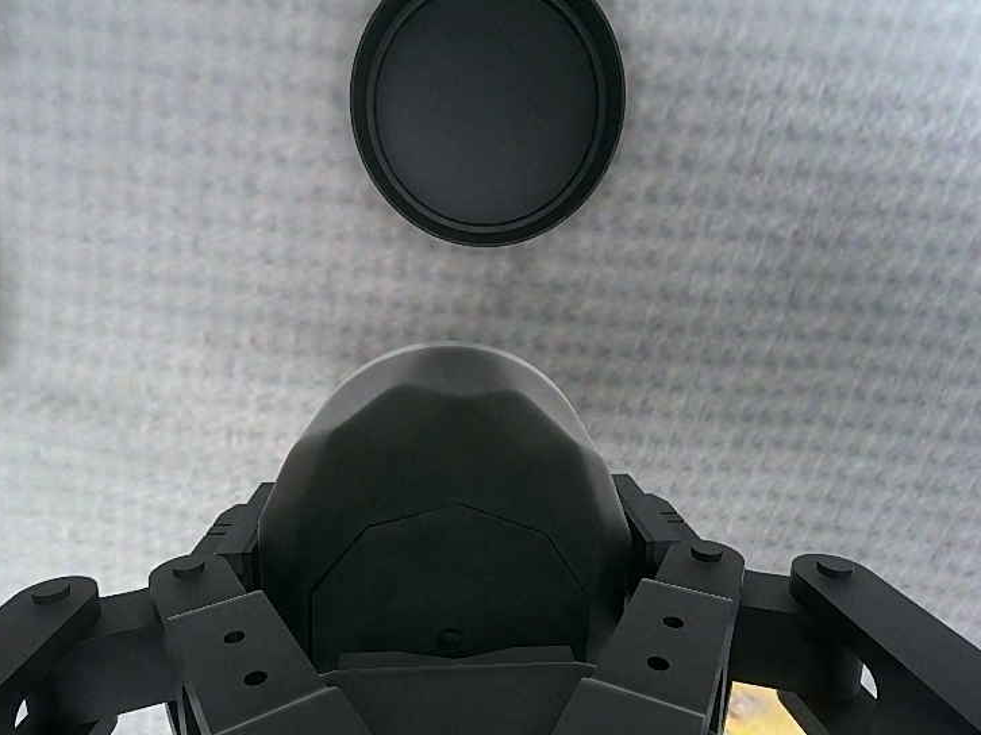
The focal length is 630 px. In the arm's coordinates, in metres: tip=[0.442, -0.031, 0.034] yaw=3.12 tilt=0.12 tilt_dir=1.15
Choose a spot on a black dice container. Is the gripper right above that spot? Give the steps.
Black dice container: pixel (480, 92)
Spot straight below the gripper: (453, 385)
Gap right in the image ≈ 0.009 m
Gap up in the image ≈ 0.100 m
Image right, in the arm's axes = (cos(yaw), sin(yaw)) = (cos(3.12), sin(3.12)) = (-1.000, 0.022)
Image up, in the arm's axes = (-sin(yaw), cos(yaw)) = (-0.022, -1.000)
Move = gap right × image right + gap up × image up = 0.009 × (-1.000, 0.022) + 0.100 × (-0.022, -1.000) = (-0.011, -0.100) m
Target = tip + move = (0.442, -0.031) + (-0.011, -0.100) = (0.431, -0.131) m
Distance to move = √((-0.011)² + (-0.100)²) = 0.101 m
Lined up (within 0.02 m)? 0.101 ≥ 0.02, so no
